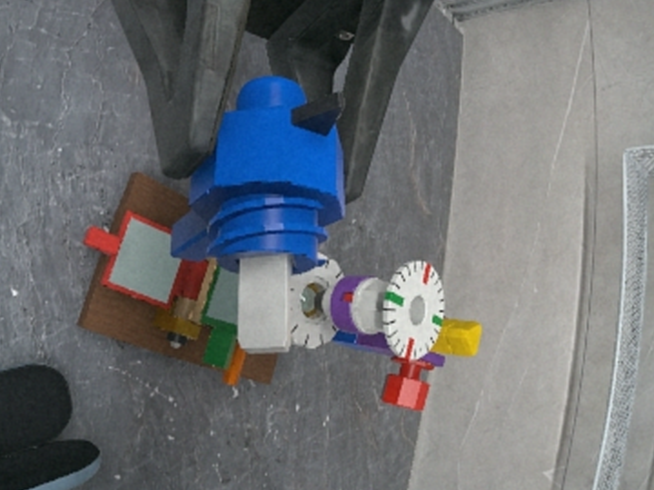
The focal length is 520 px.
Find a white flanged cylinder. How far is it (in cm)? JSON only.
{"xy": [398, 314], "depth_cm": 27.3}
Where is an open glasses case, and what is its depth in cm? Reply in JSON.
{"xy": [9, 409], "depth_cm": 32.5}
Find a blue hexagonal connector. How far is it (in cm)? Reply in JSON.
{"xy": [275, 137], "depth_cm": 9.4}
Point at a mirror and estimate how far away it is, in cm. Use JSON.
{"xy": [133, 253], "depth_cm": 37.9}
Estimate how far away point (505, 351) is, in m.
0.702
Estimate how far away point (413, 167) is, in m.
0.711
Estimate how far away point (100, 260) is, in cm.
38.3
